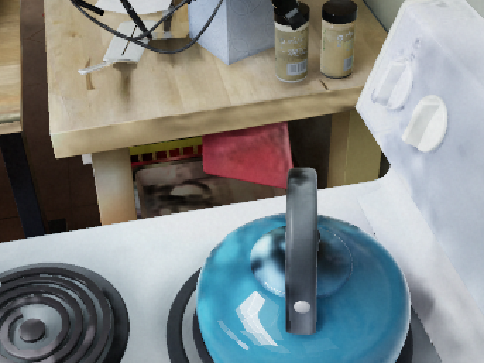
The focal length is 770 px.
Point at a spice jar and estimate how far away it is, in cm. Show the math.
Pixel: (285, 43)
Edges: (275, 52), (307, 52)
Size in pixels = 307 − 275 = 32 px
Physical size ≈ 4.5 cm
Distance = focal length × physical size / size in pixels = 770 × 4.5 / 32 = 108.3 cm
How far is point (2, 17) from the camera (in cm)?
149.3
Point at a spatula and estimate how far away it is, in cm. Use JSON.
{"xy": [116, 51], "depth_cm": 123.3}
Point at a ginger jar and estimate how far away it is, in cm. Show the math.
Pixel: (335, 57)
Edges: (321, 48), (354, 49)
Size in pixels = √((354 − 321)² + (49 − 48)²) = 33 px
Physical size ≈ 4.5 cm
Distance = focal length × physical size / size in pixels = 770 × 4.5 / 33 = 105.0 cm
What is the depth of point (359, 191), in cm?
91.9
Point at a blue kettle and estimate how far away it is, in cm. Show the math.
Pixel: (247, 317)
Edges: (203, 265), (398, 265)
Size in pixels = 398 − 203 = 195 px
Physical size ≈ 18.0 cm
Distance = focal length × physical size / size in pixels = 770 × 18.0 / 195 = 71.1 cm
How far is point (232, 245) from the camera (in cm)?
73.7
